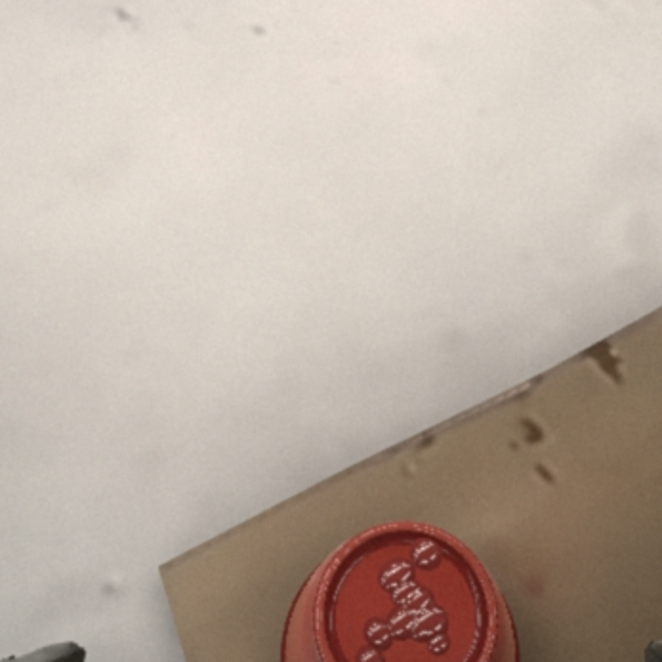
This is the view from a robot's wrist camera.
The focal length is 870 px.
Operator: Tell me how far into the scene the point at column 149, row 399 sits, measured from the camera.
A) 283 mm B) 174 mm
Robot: B)
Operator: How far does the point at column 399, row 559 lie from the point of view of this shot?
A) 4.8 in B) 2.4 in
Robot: A)
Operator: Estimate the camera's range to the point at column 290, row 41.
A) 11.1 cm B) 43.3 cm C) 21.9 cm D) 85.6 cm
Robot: C)
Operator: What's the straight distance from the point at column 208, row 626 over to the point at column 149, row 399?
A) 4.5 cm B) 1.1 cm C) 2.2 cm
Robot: A)
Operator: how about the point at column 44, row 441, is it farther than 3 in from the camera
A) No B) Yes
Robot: B)
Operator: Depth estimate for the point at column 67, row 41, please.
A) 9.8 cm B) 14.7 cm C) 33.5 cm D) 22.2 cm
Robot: D)
